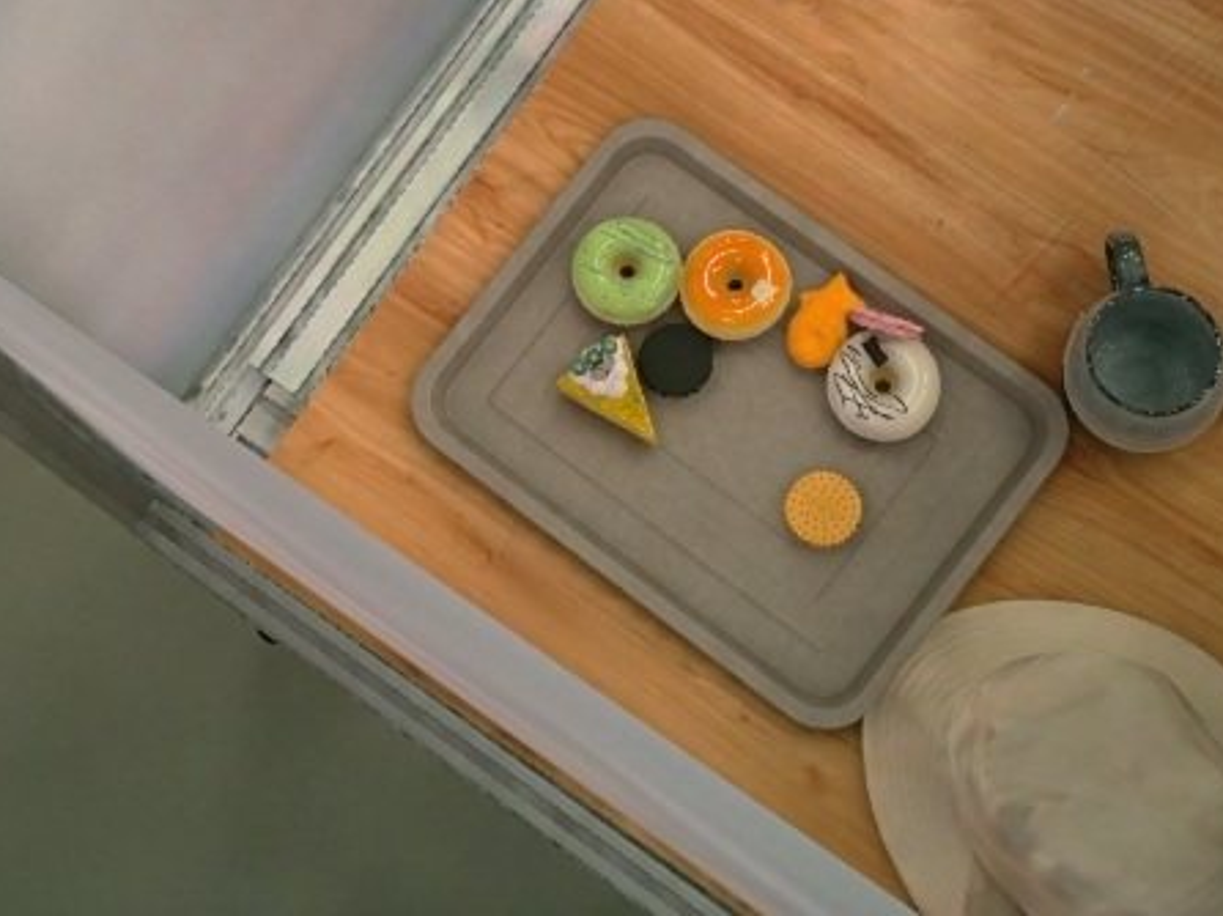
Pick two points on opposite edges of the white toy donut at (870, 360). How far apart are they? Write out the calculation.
Physical size: about 6.8 cm
Edges: (828, 372), (937, 401)
Apparent size = sqrt((937 - 828)^2 + (401 - 372)^2) = 113 px
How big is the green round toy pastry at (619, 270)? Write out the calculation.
Physical size: about 6.9 cm
Edges: (573, 270), (682, 270)
Apparent size = 682 - 573 = 109 px
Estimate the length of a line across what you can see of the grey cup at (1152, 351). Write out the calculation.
Physical size: about 10.2 cm
Edges: (1120, 446), (1175, 288)
Apparent size = sqrt((1175 - 1120)^2 + (446 - 288)^2) = 167 px
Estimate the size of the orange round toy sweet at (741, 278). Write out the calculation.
Physical size: about 6.9 cm
Edges: (696, 324), (774, 247)
Apparent size = sqrt((774 - 696)^2 + (324 - 247)^2) = 110 px
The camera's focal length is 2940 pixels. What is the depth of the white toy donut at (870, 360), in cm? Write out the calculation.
Depth = focal length * physical size / apparent size = 2940 * 6.8 / 113 = 176.9 cm
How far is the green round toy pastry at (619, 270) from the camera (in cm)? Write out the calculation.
Depth = focal length * physical size / apparent size = 2940 * 6.9 / 109 = 186.1 cm
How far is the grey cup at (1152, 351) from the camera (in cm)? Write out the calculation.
Depth = focal length * physical size / apparent size = 2940 * 10.2 / 167 = 179.6 cm
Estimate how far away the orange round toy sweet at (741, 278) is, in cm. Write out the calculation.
Depth = focal length * physical size / apparent size = 2940 * 6.9 / 110 = 184.4 cm
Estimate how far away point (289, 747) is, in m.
2.60
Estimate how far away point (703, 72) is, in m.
1.92
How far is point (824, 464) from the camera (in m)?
1.83
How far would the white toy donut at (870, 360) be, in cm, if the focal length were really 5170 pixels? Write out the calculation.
Depth = focal length * physical size / apparent size = 5170 * 6.8 / 113 = 311.1 cm
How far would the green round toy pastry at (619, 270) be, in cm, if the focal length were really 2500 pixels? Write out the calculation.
Depth = focal length * physical size / apparent size = 2500 * 6.9 / 109 = 158.3 cm
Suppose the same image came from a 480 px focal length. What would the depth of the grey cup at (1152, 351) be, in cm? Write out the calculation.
Depth = focal length * physical size / apparent size = 480 * 10.2 / 167 = 29.3 cm
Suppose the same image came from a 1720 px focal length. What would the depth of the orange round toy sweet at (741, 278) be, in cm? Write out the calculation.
Depth = focal length * physical size / apparent size = 1720 * 6.9 / 110 = 107.9 cm
